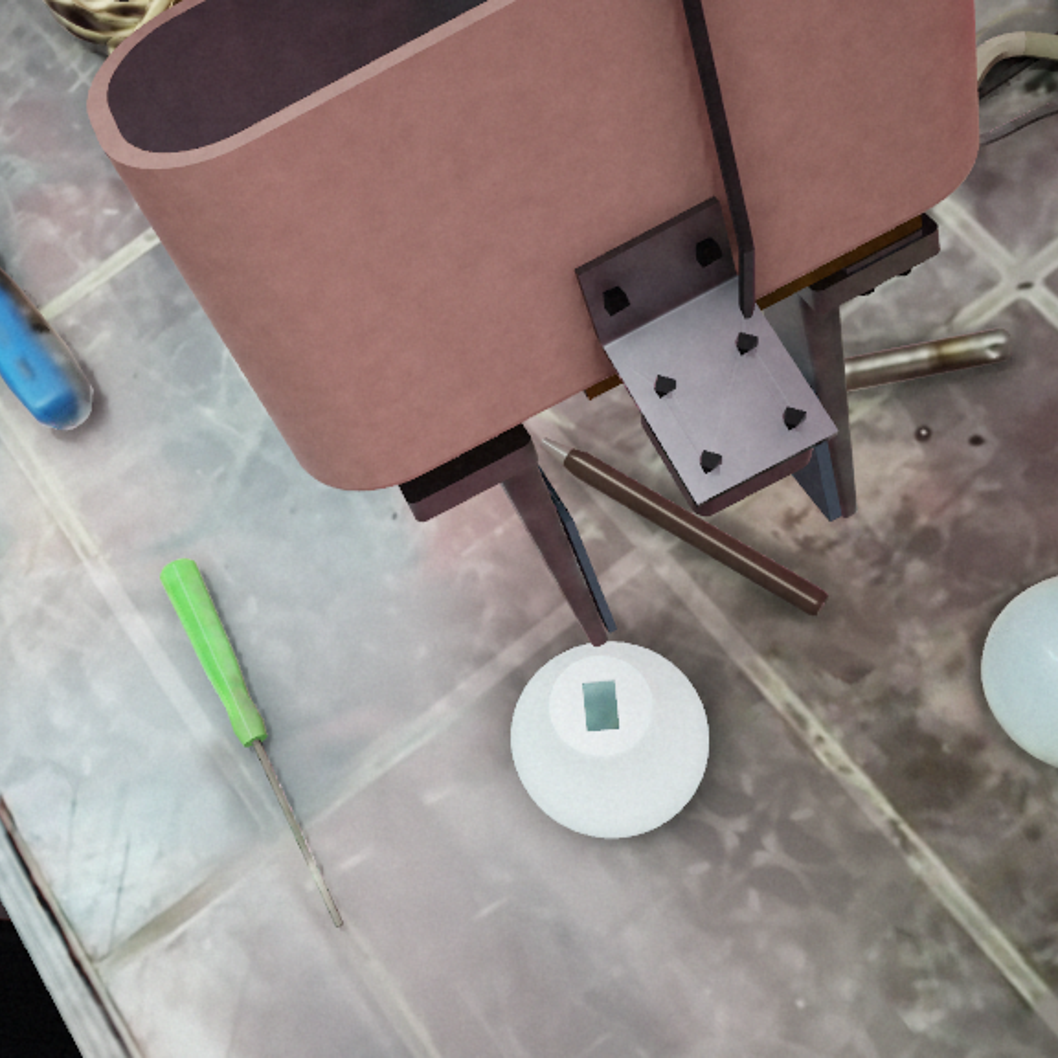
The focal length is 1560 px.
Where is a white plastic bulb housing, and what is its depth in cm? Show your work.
Pixel: (630, 757)
Endpoints: (511, 739), (709, 739)
Span in pixels = 709 - 511 = 198 px
Real span ≈ 5.7 cm
Depth = focal length * real span / span in pixels = 1560 * 5.7 / 198 = 44.9 cm
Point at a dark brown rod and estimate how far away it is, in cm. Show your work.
Pixel: (597, 469)
Endpoints: (541, 442), (822, 606)
Span in pixels = sqrt((822 - 541)^2 + (606 - 442)^2) = 325 px
Real span ≈ 10.1 cm
Depth = focal length * real span / span in pixels = 1560 * 10.1 / 325 = 48.5 cm
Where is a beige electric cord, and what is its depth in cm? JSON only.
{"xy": [1042, 50], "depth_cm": 50.9}
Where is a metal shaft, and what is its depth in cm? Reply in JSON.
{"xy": [979, 351], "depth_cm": 47.8}
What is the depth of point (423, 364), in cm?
27.3
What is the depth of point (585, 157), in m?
0.25
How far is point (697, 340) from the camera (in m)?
0.28
